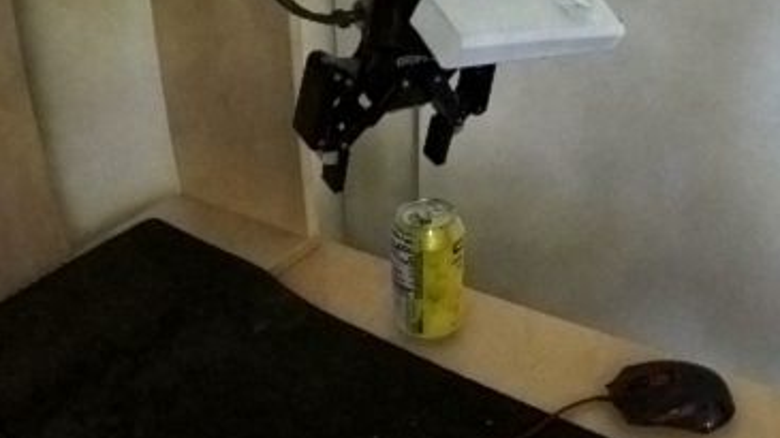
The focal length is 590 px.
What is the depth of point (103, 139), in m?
0.679
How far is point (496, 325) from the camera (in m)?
0.579
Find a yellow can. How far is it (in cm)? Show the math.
Location: (437, 233)
Edge pixels: (426, 199), (426, 339)
Size in pixels = 339 - 199 = 140 px
True size ≈ 12.9 cm
Depth = focal length × true size / size in pixels = 590 × 12.9 / 140 = 54.4 cm
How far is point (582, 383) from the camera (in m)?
0.511
